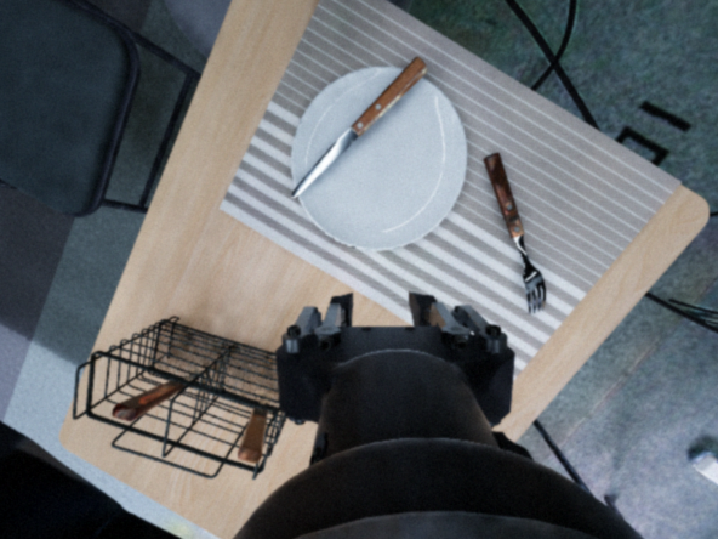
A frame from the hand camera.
<question>Which is further into the scene, the dark brown handled fork at pixel (499,180) or the folding chair at pixel (72,90)?</question>
<answer>folding chair</answer>
<question>Which is further into the scene, point (70,538) or the black wire cutlery basket at pixel (256,472)?</question>
<answer>point (70,538)</answer>
<question>Which is further into the scene, the brown wooden handled knife at pixel (388,95) or point (291,245)?</question>
<answer>point (291,245)</answer>
<question>Which is further into the scene, point (248,170) or point (47,120)?</question>
<answer>point (47,120)</answer>
<question>Range to point (72,75), in mm? Just the number.</question>
<answer>532</answer>
